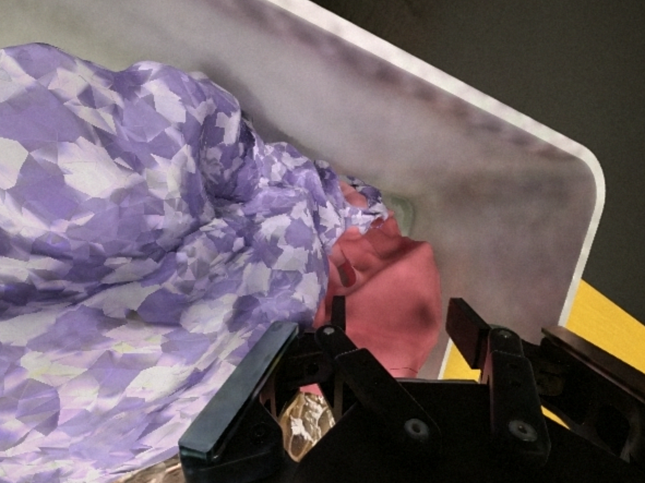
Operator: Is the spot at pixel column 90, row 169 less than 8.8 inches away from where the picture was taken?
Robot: Yes.
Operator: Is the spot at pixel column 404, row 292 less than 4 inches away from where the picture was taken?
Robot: No.
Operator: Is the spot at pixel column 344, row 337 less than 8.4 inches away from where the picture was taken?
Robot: Yes.
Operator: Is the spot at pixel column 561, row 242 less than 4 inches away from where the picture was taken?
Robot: No.
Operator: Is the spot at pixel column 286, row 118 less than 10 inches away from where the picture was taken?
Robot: Yes.
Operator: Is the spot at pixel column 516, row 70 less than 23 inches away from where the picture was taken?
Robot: No.
